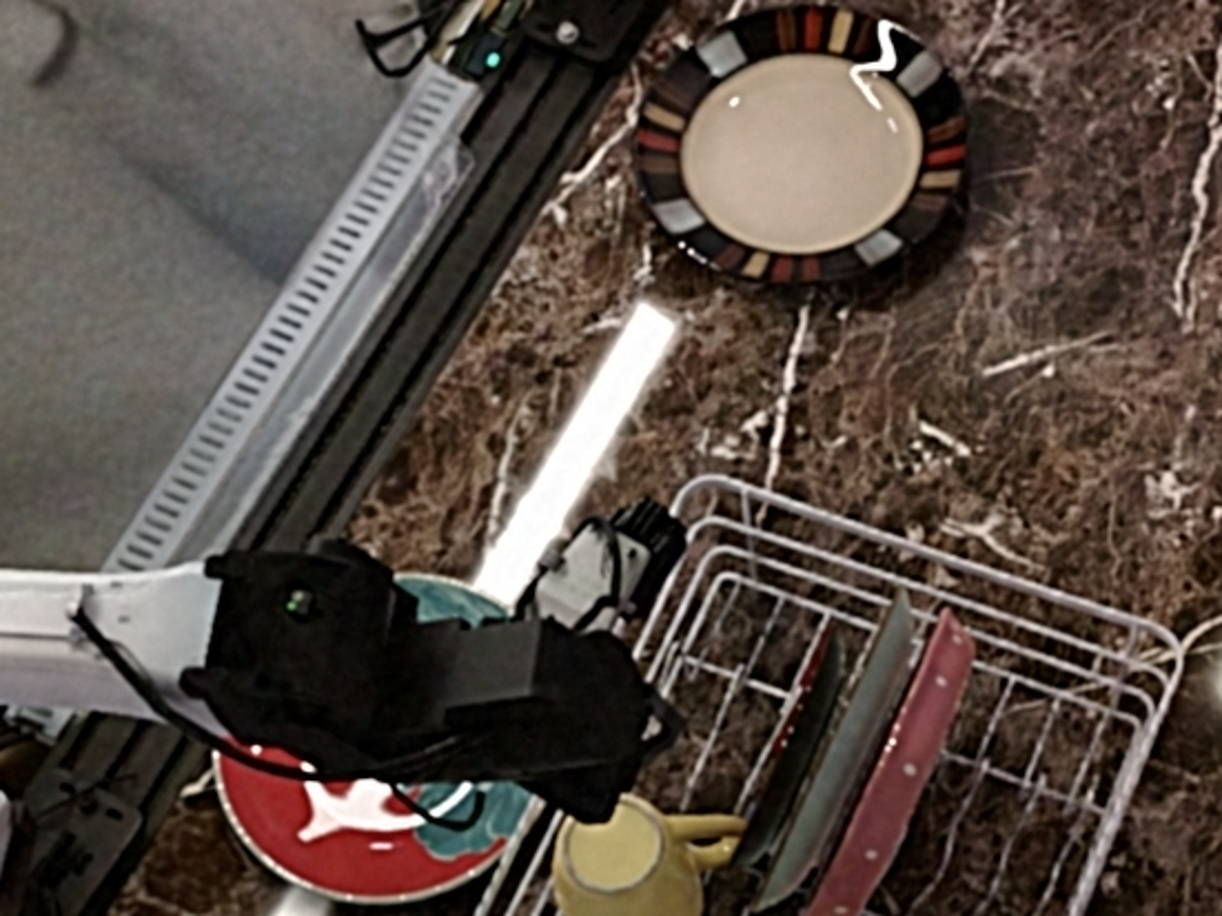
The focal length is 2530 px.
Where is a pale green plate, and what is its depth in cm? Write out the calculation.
Pixel: (821, 799)
Edge pixels: (777, 902), (911, 612)
Apparent span = sqrt((911 - 777)^2 + (902 - 612)^2) = 319 px
Physical span: about 17.4 cm
Depth = focal length * physical span / apparent span = 2530 * 17.4 / 319 = 138.0 cm
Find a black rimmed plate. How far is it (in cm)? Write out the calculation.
Pixel: (832, 131)
Edge pixels: (632, 145), (971, 145)
Apparent span = 971 - 632 = 339 px
Physical span: about 22.4 cm
Depth = focal length * physical span / apparent span = 2530 * 22.4 / 339 = 167.2 cm
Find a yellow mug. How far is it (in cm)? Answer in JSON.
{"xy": [626, 879], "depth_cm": 136.7}
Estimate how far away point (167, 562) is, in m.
1.60
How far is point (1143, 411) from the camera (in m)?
1.60
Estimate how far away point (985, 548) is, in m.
1.57
